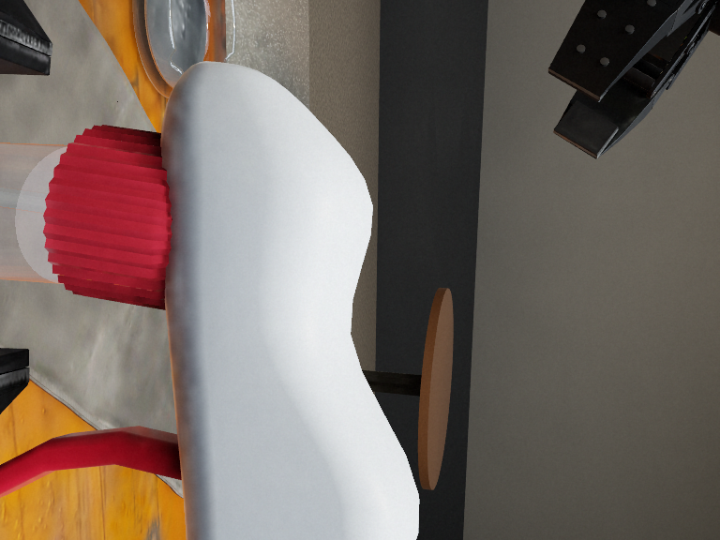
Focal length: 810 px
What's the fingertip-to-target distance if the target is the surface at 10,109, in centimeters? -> I estimate 24.7 centimeters.
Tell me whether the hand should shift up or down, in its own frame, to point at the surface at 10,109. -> Go up.
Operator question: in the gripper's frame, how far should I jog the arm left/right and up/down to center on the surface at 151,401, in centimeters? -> Move the gripper 10.7 centimeters left and 10.2 centimeters down.
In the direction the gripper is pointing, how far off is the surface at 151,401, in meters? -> I'd say 0.373 meters.
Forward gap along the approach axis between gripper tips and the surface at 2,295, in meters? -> It's 0.211 meters.
